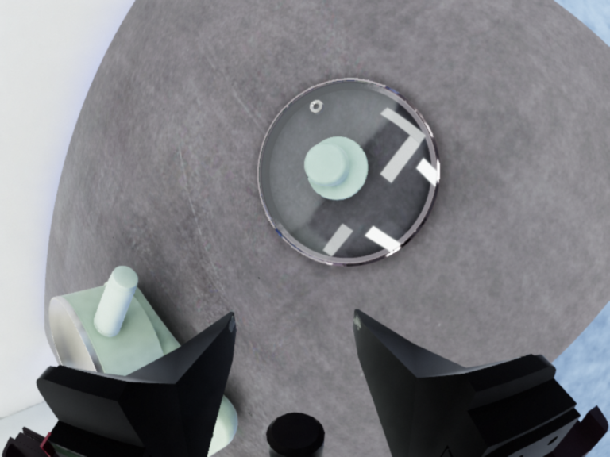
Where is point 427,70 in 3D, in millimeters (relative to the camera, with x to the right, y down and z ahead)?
(101, -130, 200)

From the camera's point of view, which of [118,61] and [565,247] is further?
[118,61]

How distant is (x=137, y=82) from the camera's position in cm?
35.2

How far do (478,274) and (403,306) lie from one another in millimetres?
68

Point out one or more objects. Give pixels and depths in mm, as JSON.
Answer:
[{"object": "clear lid", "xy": [337, 170], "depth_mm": 190}]

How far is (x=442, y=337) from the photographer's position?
21.3 centimetres

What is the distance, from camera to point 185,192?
1.035 ft

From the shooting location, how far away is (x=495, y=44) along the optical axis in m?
0.172

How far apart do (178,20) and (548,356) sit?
22.85 inches

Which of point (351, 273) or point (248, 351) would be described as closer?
point (351, 273)

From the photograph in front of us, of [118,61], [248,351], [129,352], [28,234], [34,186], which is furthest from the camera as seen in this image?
[28,234]

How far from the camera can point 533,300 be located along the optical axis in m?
0.179

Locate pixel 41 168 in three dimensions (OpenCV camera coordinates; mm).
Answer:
(-584, -133, 449)

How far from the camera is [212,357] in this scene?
9.1 centimetres

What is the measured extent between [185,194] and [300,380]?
9.50 inches

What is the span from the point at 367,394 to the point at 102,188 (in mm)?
486

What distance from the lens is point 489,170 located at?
18.9 centimetres

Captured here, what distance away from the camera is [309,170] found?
0.648 ft
